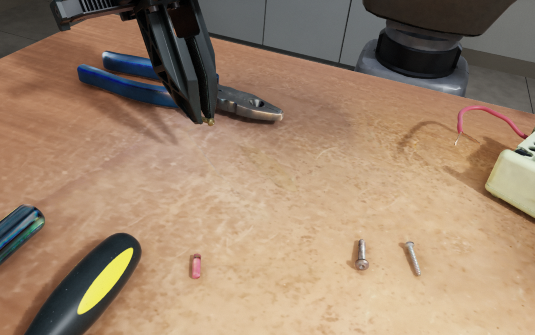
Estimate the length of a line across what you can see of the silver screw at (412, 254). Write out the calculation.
Physical size ~ 2.0 cm
Opposite edges: (407, 241), (420, 272)
Size in pixels = sqrt((420 - 407)**2 + (272 - 241)**2) = 34 px
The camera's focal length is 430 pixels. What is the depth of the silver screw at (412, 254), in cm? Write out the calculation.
Distance = focal length * physical size / size in pixels = 430 * 2.0 / 34 = 25.3 cm
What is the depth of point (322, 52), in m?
2.11
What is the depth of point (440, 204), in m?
0.30
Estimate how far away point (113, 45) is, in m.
0.45
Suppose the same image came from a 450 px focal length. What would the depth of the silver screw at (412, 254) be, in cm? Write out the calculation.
Distance = focal length * physical size / size in pixels = 450 * 2.0 / 34 = 26.5 cm
